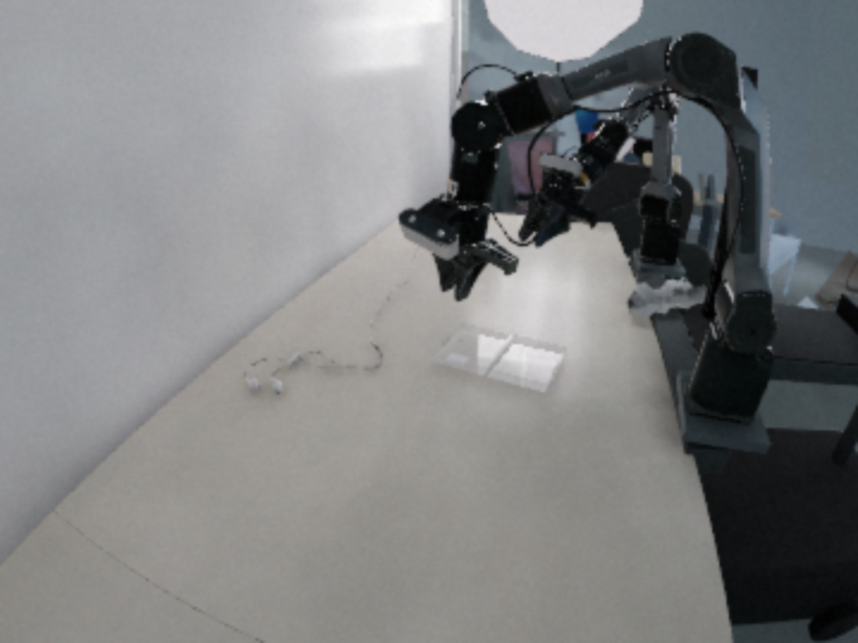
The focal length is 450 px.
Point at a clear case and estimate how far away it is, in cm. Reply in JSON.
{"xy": [534, 362], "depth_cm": 66.8}
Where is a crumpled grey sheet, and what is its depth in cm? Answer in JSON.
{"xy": [648, 297], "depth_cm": 85.1}
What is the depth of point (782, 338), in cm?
69.3
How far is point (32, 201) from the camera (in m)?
0.31
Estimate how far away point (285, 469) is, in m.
0.46
